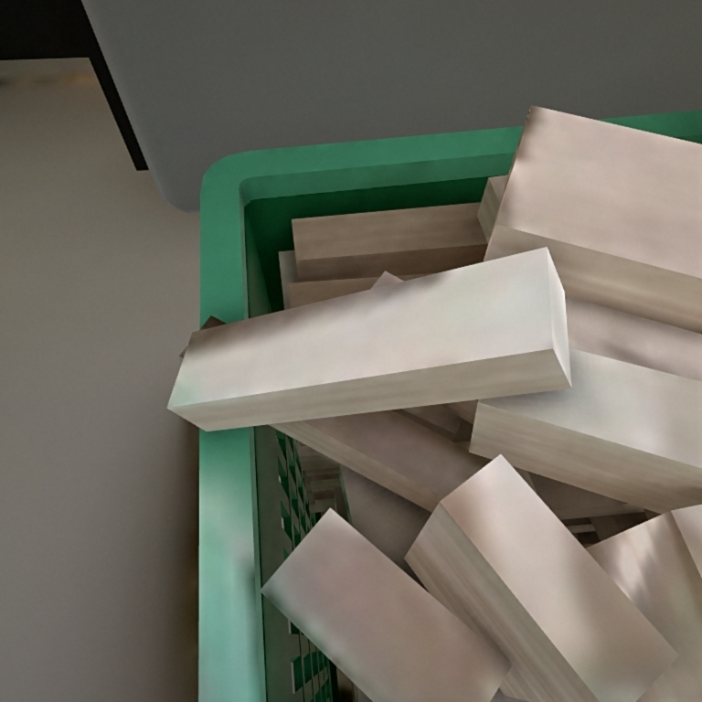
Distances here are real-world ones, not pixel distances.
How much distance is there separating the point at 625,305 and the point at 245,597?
0.132 meters

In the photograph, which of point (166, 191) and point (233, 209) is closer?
point (233, 209)

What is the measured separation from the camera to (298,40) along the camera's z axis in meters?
0.227

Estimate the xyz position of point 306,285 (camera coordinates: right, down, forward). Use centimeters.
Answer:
(-1.8, -2.7, 22.8)

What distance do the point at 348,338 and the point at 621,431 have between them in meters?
0.062

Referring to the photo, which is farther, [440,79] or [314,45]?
[440,79]

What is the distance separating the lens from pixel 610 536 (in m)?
0.231

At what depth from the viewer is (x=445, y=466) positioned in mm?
172

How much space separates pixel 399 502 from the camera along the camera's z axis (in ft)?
0.612

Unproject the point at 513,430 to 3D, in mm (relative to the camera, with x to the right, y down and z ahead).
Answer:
(38, 19, 131)

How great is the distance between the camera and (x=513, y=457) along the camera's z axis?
0.149 m

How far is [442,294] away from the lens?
0.123 m

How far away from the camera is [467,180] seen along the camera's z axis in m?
0.257

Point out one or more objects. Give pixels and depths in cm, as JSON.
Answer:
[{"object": "wood offcut", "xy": [394, 331], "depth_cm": 12.5}]

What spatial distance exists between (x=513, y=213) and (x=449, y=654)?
10.9 cm

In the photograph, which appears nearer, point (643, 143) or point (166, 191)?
point (643, 143)

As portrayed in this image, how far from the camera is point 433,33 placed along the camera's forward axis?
0.235m

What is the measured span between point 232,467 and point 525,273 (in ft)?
0.360
